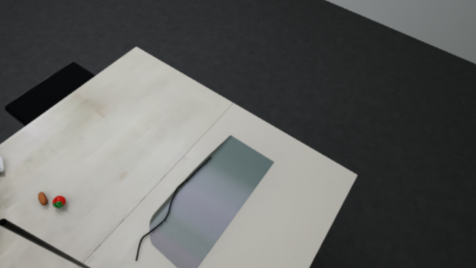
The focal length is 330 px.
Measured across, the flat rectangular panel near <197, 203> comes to 0.213 m.
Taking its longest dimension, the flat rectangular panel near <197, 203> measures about 0.496 m.
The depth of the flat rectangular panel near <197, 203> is 1.142 m.
